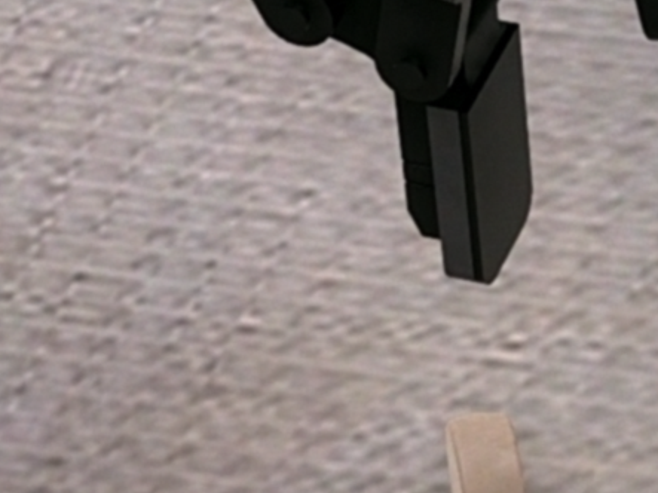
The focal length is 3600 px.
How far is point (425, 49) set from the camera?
527mm

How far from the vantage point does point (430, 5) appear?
0.521 m

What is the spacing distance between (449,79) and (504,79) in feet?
0.064

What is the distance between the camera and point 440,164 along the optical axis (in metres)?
0.543

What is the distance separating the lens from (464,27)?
1.723ft

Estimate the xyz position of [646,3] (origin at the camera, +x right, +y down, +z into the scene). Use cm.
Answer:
(4.4, -3.3, 49.8)

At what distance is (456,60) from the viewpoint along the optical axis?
528 mm

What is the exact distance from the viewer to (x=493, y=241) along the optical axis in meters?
0.557

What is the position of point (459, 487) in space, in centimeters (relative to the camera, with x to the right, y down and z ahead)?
(2.1, 4.0, 59.2)

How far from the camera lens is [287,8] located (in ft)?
1.739

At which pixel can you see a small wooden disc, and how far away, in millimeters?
[492, 462], 589 millimeters

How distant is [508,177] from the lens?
1.830ft

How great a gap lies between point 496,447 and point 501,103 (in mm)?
70
